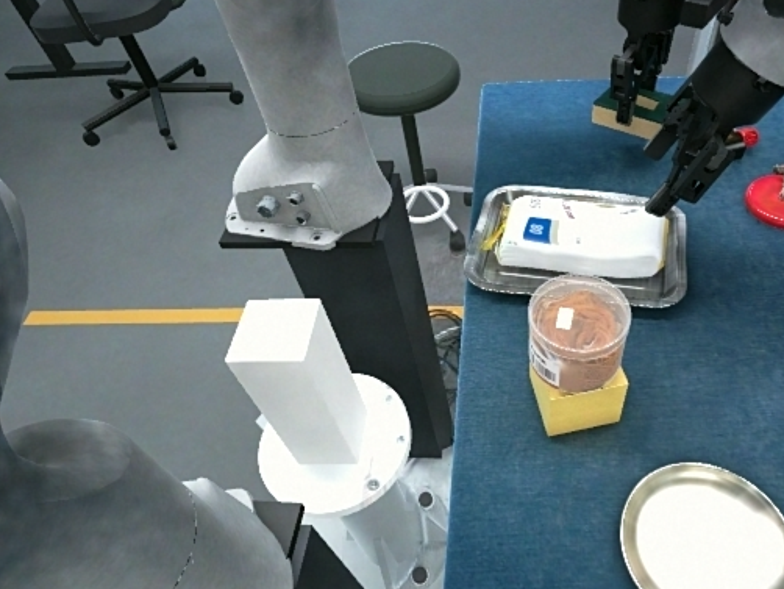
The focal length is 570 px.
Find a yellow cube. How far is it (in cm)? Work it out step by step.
Location: (581, 410)
Endpoints: (535, 398), (623, 402)
Span in the image = √((623 - 535)² + (402 - 398)²) = 88 px
Actual span ≈ 8.2 cm
Distance = focal length · actual span / span in the image = 570 · 8.2 / 88 = 53.1 cm
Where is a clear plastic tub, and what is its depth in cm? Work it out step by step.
Location: (577, 377)
Endpoints: (529, 359), (619, 368)
Span in the image = √((619 - 529)² + (368 - 359)²) = 90 px
Actual span ≈ 7.7 cm
Distance = focal length · actual span / span in the image = 570 · 7.7 / 90 = 48.8 cm
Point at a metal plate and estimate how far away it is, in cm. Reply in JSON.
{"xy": [680, 522], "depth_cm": 47.6}
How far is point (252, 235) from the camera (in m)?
0.740
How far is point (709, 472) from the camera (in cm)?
49.5
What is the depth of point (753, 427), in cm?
53.0
